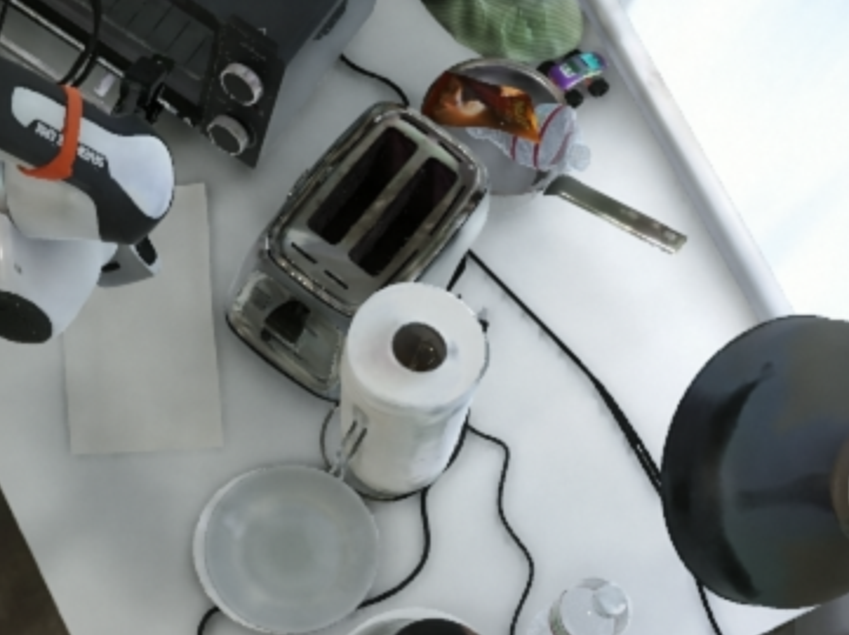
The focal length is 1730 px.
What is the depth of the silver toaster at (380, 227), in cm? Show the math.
Physical size ≈ 28.5 cm
Edges: (256, 352), (463, 146)
Size in the image = sqrt((463 - 256)^2 + (352 - 146)^2) = 292 px
Distance from the camera = focal length * physical size / size in the image = 1730 * 28.5 / 292 = 168.9 cm
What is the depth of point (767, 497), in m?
1.122
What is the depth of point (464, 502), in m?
1.733
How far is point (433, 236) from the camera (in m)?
1.606
